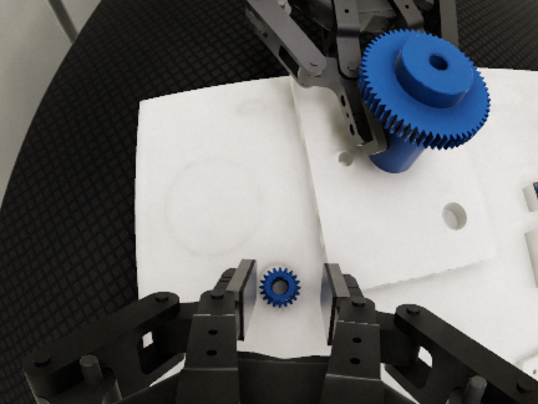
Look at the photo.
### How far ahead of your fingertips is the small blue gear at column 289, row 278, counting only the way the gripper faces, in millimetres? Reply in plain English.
Looks like 15 mm.

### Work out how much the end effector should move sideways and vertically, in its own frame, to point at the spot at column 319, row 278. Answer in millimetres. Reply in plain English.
The alignment correction needed for the spot at column 319, row 278 in gripper coordinates is 16 mm to the right and 11 mm down.

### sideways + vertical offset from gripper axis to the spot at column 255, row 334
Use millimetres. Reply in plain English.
Adjust 19 mm to the left and 39 mm down.

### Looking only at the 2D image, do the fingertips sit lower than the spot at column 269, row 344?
No.

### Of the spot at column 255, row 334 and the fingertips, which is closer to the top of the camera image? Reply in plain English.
The fingertips are nearer the top of the camera image than the spot at column 255, row 334.

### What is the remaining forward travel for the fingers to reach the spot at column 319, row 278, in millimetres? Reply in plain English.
The spot at column 319, row 278 is 34 mm ahead.

